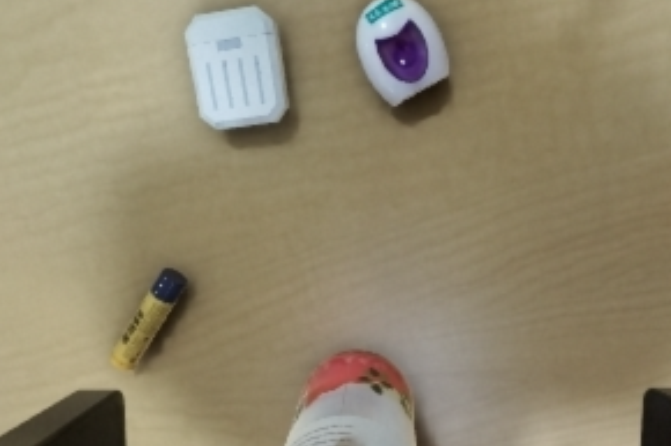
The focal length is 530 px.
The forward distance from the fingertips along the approach axis to the yellow lip balm at (133, 347) is 8 inches.
The forward distance from the fingertips along the approach axis to the white earbud case at (251, 61) is 7 inches.
The forward distance from the fingertips along the approach axis to the small white container at (417, 54) is 6 inches.
The forward distance from the fingertips along the approach axis to the point at (163, 172) is 8 inches.
Relative to the end effector, the yellow lip balm at (133, 347) falls on the left.
To reach the small white container at (417, 54), the hand has to go right.
The gripper's vertical error to the small white container at (417, 54), expressed in its own frame, is 5 inches up.
To reach the white earbud case at (251, 61), the hand has to go left.
